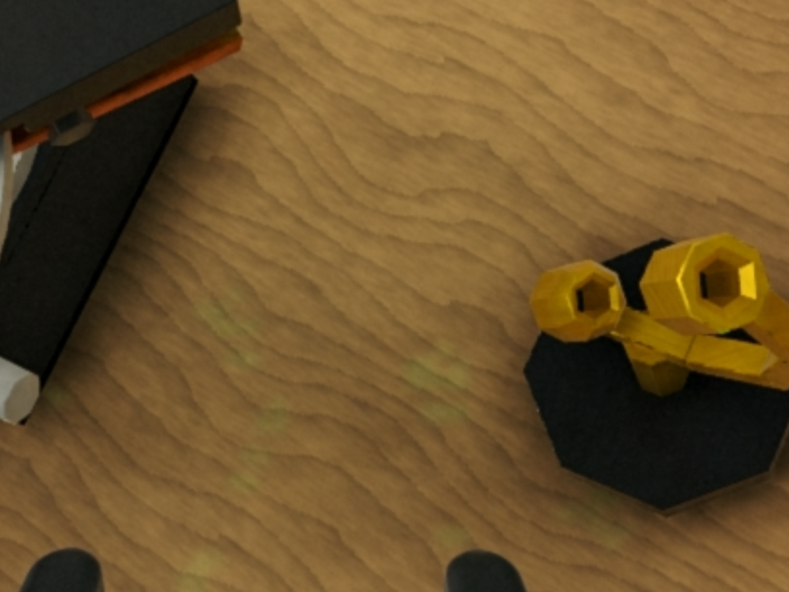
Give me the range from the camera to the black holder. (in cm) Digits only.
14.4
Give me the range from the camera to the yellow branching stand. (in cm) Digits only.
21.8
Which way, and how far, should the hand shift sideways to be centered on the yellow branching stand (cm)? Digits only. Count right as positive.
6.6
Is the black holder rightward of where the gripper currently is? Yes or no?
no
